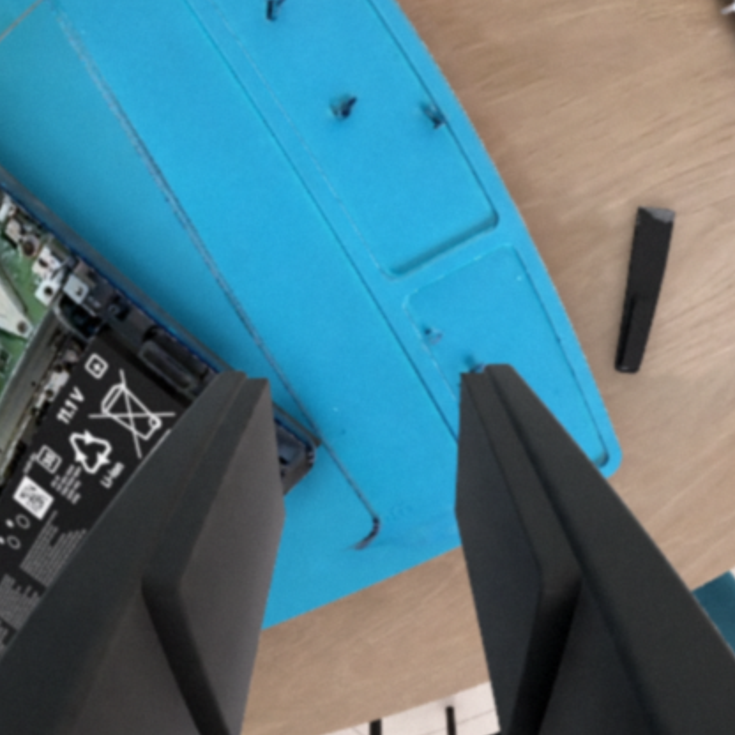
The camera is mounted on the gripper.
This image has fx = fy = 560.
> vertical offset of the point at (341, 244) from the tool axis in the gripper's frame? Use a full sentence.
In gripper coordinates, the vertical delta from the gripper's pointing axis to the point at (341, 244) is 1.4 cm up.
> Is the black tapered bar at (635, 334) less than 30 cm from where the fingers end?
Yes.
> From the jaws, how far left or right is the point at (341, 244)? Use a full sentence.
The side-to-side move that centers the gripper on the point at (341, 244) is 0.9 cm to the left.
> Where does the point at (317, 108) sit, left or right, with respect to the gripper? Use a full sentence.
Measured against the claw, the point at (317, 108) lies left.
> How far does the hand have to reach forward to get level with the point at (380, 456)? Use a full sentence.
The approach-axis offset between the TCP and the point at (380, 456) is 10.8 cm.
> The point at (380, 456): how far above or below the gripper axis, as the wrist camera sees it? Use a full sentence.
To line the gripper up with the point at (380, 456) in its own frame, it must move 6.1 cm down.
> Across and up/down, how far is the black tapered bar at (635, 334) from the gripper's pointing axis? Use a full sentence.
The alignment correction needed for the black tapered bar at (635, 334) in gripper coordinates is 9.2 cm to the right and 1.3 cm down.
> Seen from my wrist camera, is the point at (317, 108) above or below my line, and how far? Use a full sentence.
To bring the jaws onto the point at (317, 108) vertically in the wrist view, the gripper should travel 5.8 cm up.
